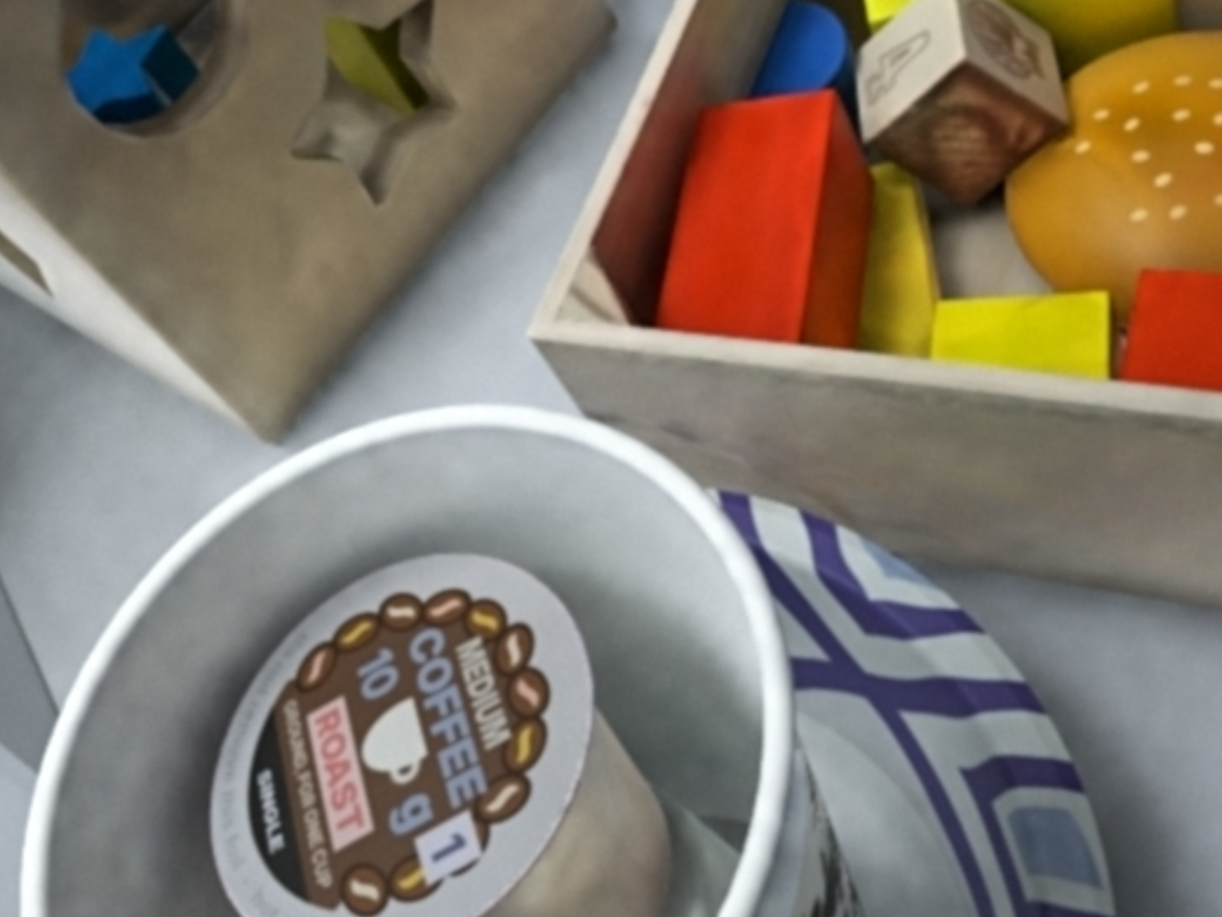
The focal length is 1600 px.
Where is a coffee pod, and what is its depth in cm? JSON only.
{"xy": [450, 720], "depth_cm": 18.7}
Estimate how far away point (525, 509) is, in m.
0.204
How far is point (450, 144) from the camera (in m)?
0.375
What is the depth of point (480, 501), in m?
0.205
